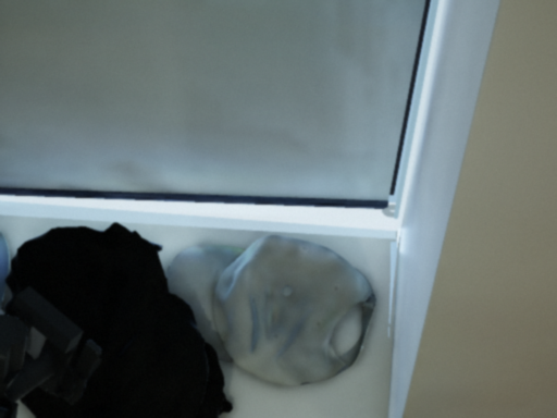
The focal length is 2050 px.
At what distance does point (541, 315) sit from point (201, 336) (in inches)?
32.59

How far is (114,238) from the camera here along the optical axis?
2.75m

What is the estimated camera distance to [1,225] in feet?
9.29

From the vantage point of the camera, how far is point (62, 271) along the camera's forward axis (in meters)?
2.73

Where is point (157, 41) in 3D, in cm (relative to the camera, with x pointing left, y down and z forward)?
(14.1, -19.4, 239.2)

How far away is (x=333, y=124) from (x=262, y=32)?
0.851ft

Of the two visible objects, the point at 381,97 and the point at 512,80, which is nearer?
the point at 512,80

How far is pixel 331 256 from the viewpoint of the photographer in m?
2.75

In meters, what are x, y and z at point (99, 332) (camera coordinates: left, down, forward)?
(0.237, 0.164, 2.722)

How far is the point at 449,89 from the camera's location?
191.7cm

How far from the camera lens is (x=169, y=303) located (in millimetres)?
2731

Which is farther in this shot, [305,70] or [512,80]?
[305,70]

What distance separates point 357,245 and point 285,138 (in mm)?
263

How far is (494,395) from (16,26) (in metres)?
0.69

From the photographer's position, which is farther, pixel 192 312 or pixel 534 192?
pixel 192 312

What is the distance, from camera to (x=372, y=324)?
2784mm

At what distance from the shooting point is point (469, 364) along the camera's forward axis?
2.12m
